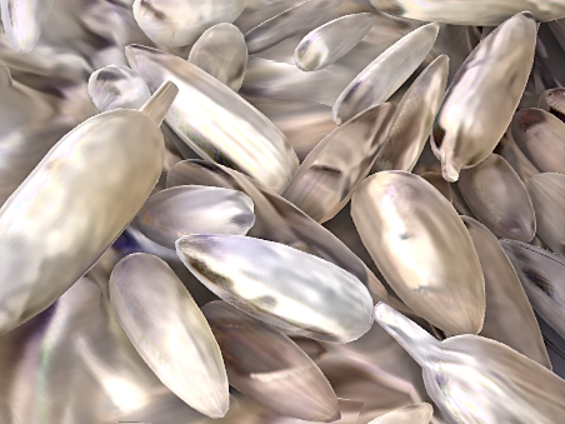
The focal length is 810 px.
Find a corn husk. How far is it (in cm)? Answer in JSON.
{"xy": [359, 141], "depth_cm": 67.6}
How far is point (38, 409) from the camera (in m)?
0.554
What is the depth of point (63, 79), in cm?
68.9
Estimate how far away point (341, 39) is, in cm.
76.1
